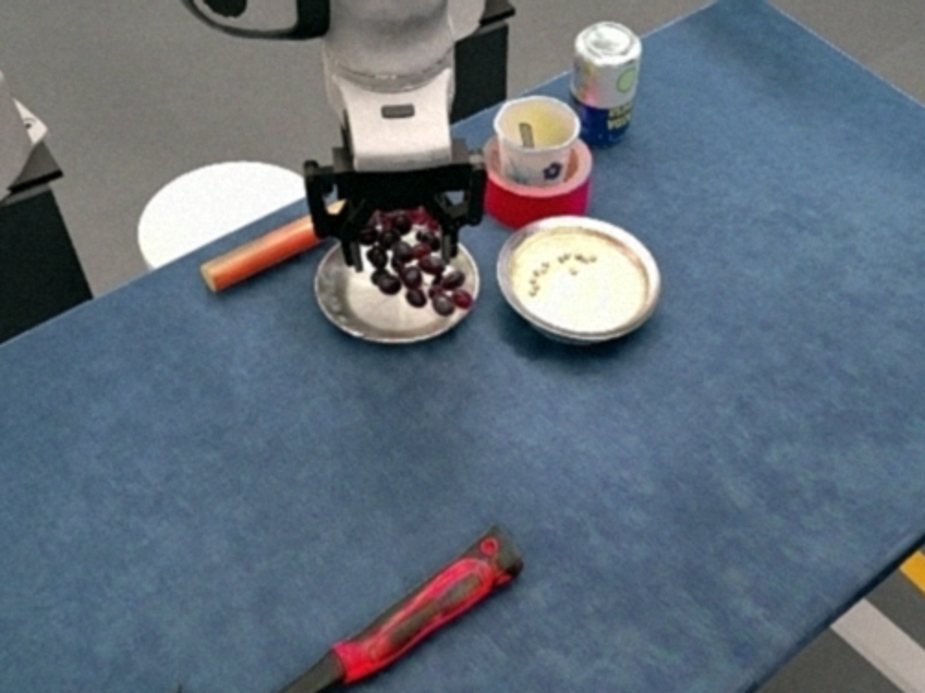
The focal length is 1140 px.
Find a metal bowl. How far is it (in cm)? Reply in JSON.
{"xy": [542, 227], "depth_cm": 97.9}
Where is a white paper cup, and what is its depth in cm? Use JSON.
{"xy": [531, 164], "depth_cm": 99.2}
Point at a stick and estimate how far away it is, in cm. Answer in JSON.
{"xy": [253, 251], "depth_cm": 96.7}
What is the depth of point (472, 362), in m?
0.94
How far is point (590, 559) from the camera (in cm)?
83.0
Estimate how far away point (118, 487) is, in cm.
84.4
